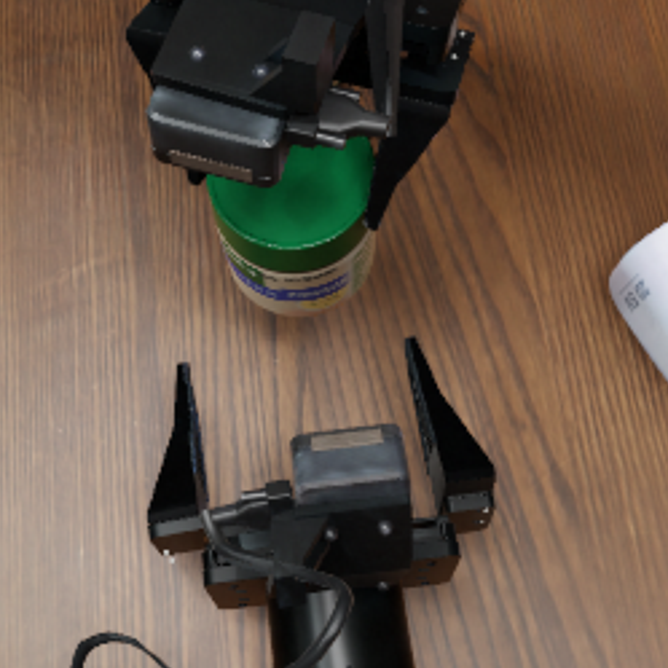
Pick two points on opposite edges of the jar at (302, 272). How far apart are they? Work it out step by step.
Physical size ~ 6.0 cm
Opposite edges: (230, 272), (369, 272)
Apparent size = 369 - 230 = 139 px
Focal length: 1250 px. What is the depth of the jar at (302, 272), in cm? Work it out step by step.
Depth = focal length * physical size / apparent size = 1250 * 6.0 / 139 = 54.0 cm
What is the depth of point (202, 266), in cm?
64.3
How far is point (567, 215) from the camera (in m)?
0.65
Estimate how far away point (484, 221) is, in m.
0.65
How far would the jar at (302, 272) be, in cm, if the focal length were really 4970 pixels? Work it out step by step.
Depth = focal length * physical size / apparent size = 4970 * 6.0 / 139 = 214.5 cm
